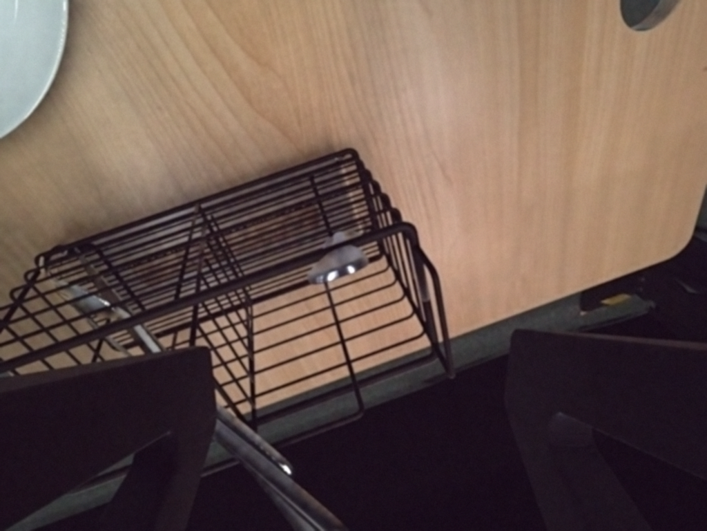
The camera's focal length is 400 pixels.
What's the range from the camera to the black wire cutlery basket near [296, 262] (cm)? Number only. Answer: 15.6
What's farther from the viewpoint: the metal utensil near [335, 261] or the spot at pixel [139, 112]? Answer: spot at pixel [139, 112]
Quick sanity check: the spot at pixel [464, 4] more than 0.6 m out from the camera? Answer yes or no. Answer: no
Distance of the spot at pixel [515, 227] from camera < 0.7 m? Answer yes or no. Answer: yes
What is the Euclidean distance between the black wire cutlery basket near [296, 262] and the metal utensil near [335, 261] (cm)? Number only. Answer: 5.4
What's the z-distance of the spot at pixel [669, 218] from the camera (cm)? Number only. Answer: 37.4
